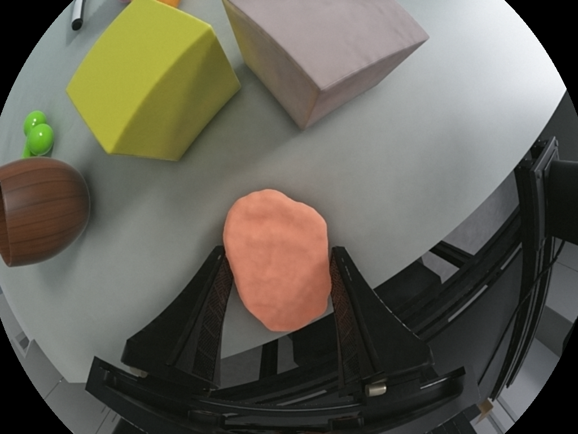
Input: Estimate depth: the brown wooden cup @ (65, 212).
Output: roughly 8.1cm
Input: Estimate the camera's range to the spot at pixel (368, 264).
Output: roughly 12.9cm
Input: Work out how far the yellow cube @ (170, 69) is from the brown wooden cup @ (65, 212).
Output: roughly 11.9cm
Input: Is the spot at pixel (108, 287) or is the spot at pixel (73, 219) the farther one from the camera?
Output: the spot at pixel (108, 287)
